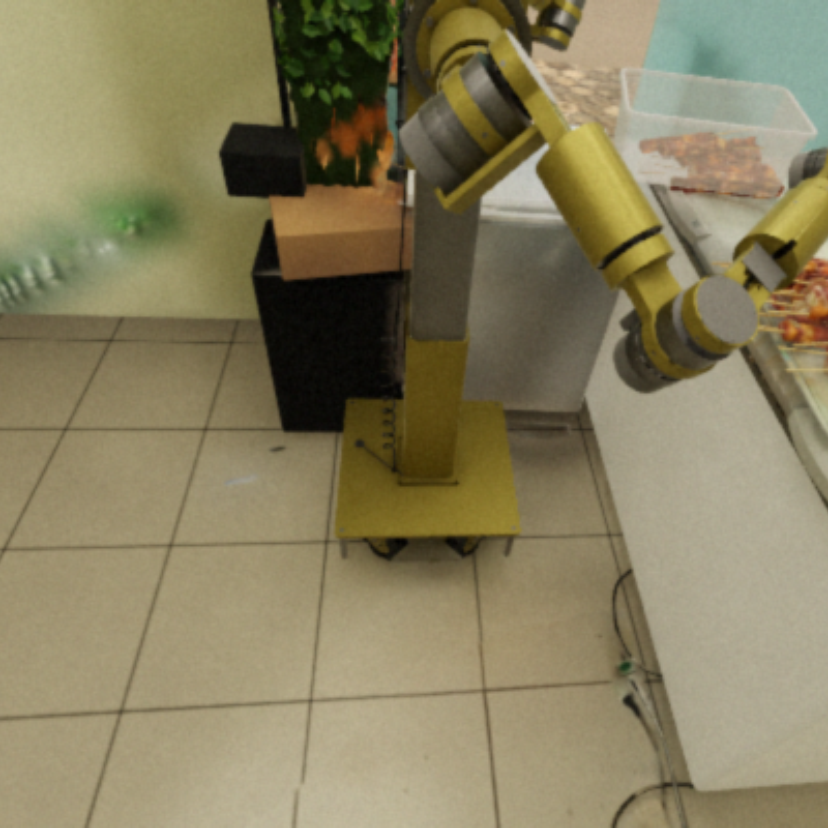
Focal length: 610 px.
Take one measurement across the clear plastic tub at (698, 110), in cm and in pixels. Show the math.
Real size ≈ 45.9 cm
Opposite edges: (616, 122), (805, 144)
Size in pixels = √((805 − 616)² + (144 − 122)²) = 190 px
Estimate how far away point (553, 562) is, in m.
1.92
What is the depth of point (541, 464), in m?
2.18
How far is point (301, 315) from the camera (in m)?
1.73
